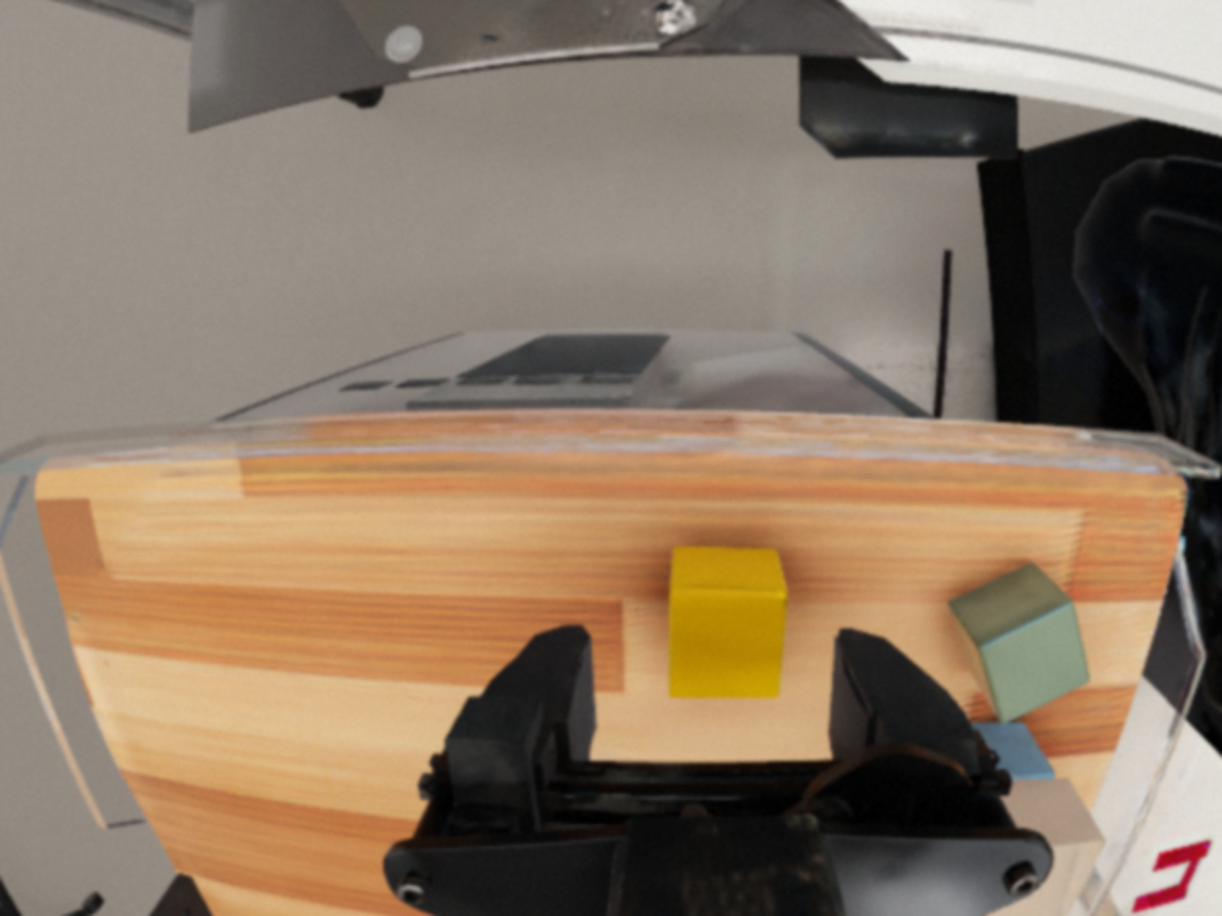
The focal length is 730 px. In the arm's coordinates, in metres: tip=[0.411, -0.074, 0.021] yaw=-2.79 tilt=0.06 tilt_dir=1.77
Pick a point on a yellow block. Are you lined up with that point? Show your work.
Yellow block: pixel (743, 649)
Where the gripper would land: (710, 633)
Offset right in the picture ~ 0.008 m
Offset up in the picture ~ -0.005 m
Picture right, in the arm's axes = (cos(yaw), sin(yaw)) = (cos(-2.79), sin(-2.79)) = (-0.939, -0.344)
Picture up, in the arm's axes = (-sin(yaw), cos(yaw)) = (0.344, -0.939)
Move = offset right * picture right + offset up * picture up = 0.008 * (-0.939, -0.344) + (-0.005) * (0.344, -0.939) = (-0.009, 0.002) m
New position = tip + move = (0.411, -0.074) + (-0.009, 0.002) = (0.402, -0.072) m
Distance to move = sqrt((-0.009)**2 + 0.002**2) = 0.009 m
Lined up (within 0.02 m)? 0.009 < 0.02, so yes
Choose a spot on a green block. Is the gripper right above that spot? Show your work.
Green block: pixel (1041, 639)
Where the gripper would land: (710, 633)
Offset right in the picture ~ 0.087 m
Offset up in the picture ~ -0.003 m
Picture right, in the arm's axes = (cos(yaw), sin(yaw)) = (cos(-2.79), sin(-2.79)) = (-0.939, -0.344)
Picture up, in the arm's axes = (-sin(yaw), cos(yaw)) = (0.344, -0.939)
Move = offset right * picture right + offset up * picture up = 0.087 * (-0.939, -0.344) + (-0.003) * (0.344, -0.939) = (-0.083, -0.027) m
New position = tip + move = (0.411, -0.074) + (-0.083, -0.027) = (0.328, -0.101) m
Distance to move = sqrt((-0.083)**2 + (-0.027)**2) = 0.087 m
Lined up (within 0.02 m)? 0.087 >= 0.02, so no
